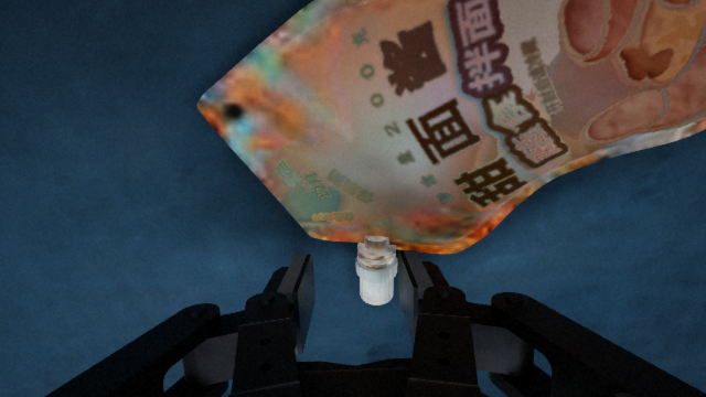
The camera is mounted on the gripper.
Operator: Please say if pixel x=21, y=291 is on the left or right of the tool.
Robot: Left
Operator: Vertically, in the tool's frame, how far is it from the tool tip's line to pixel x=21, y=291?
Robot: Down by 1.8 cm
Operator: Work out how the tool tip must move in its own frame to touch pixel x=322, y=343.
Robot: Left by 1.7 cm, down by 5.1 cm, forward by 3.6 cm
Operator: The gripper should point straight at pixel x=664, y=251. How far must it move in each in-plane direction?
Robot: Right by 14.0 cm, up by 0.4 cm
Operator: How far must I push the gripper forward so the fingertips line up with pixel x=664, y=251?
Robot: 2.3 cm
Operator: How far forward of the tool tip is pixel x=21, y=291, along the tool axis?
Robot: 2.7 cm
